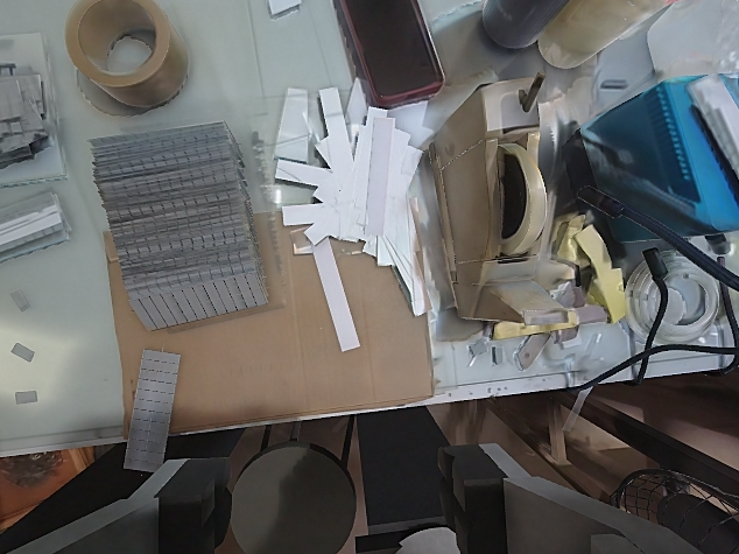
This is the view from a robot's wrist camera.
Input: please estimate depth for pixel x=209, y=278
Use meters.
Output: about 0.299 metres
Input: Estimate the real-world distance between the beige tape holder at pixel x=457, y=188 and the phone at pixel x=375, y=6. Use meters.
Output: about 0.217 metres
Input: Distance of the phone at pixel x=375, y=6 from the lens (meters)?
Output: about 0.320 metres
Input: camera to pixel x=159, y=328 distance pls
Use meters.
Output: about 0.312 metres
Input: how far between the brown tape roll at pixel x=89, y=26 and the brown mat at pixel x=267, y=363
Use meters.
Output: about 0.386 metres
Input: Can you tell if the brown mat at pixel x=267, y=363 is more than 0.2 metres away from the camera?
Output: yes
